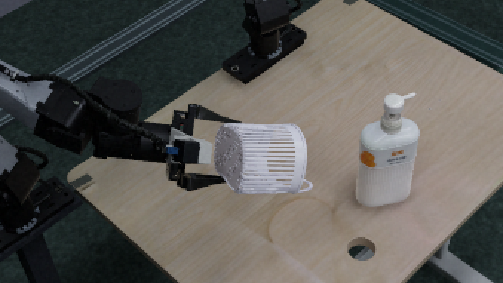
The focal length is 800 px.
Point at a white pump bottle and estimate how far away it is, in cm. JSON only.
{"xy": [395, 163], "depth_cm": 135.5}
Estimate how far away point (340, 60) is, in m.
1.715
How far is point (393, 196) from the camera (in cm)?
142.2
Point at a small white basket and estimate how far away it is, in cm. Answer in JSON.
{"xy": [233, 148], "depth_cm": 114.2}
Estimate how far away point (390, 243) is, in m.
1.382
